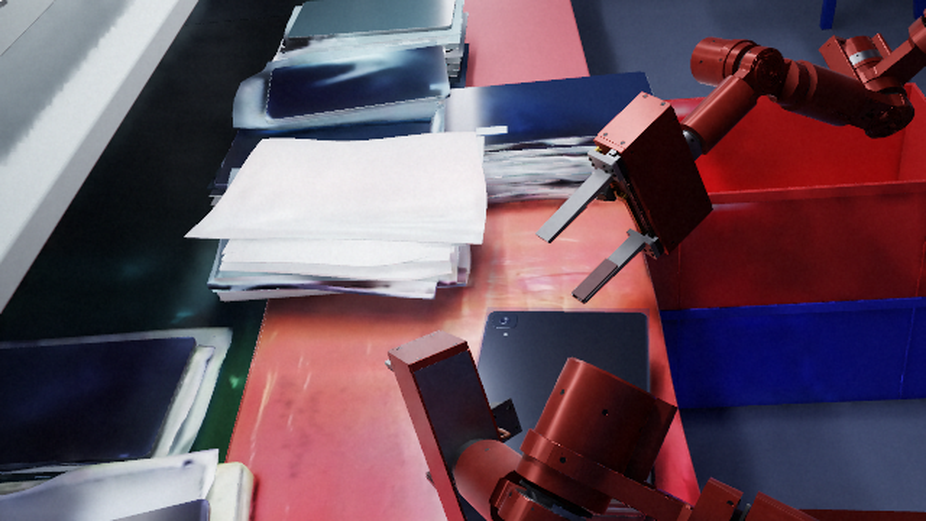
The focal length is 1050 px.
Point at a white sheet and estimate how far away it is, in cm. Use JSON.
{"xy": [277, 249], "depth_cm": 117.0}
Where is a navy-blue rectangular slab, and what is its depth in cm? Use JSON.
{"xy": [408, 84], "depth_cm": 151.0}
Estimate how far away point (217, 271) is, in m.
1.189
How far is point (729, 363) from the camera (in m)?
2.057
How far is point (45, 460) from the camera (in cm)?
105.8
